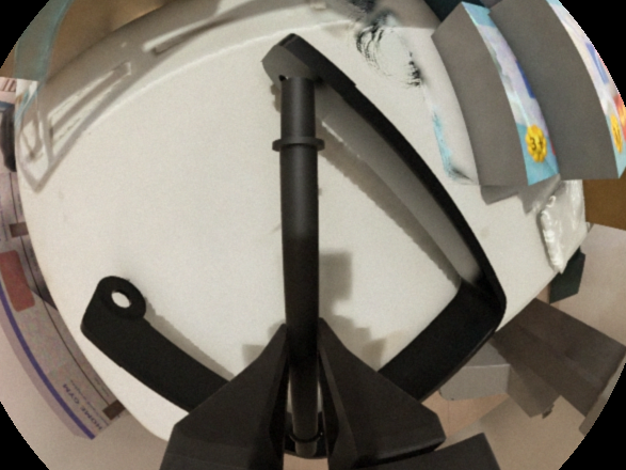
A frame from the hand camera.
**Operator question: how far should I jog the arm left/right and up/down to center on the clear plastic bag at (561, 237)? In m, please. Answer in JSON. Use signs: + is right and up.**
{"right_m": 0.272, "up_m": 0.027}

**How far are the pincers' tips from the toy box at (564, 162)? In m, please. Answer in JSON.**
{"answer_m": 0.210}

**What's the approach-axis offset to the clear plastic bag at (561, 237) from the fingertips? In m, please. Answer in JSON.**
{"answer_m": 0.045}

